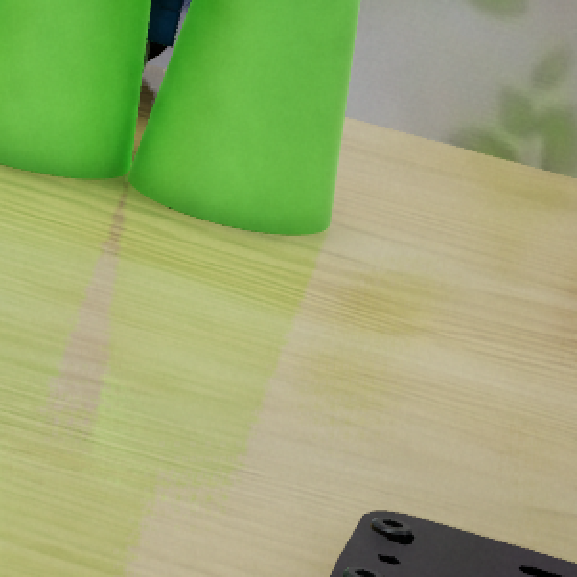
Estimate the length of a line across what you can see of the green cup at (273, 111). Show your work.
Real size ≈ 5.5 cm
Edges: (157, 95), (344, 121)
Apparent size = sqrt((344 - 157)^2 + (121 - 95)^2) = 189 px
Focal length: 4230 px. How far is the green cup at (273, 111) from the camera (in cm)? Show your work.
Distance from the camera = focal length * real size / apparent size = 4230 * 5.5 / 189 = 123.1 cm
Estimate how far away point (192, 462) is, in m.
1.008
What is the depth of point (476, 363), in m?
1.143
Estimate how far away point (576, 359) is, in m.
1.168
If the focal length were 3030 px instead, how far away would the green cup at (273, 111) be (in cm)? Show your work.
Distance from the camera = focal length * real size / apparent size = 3030 * 5.5 / 189 = 88.2 cm
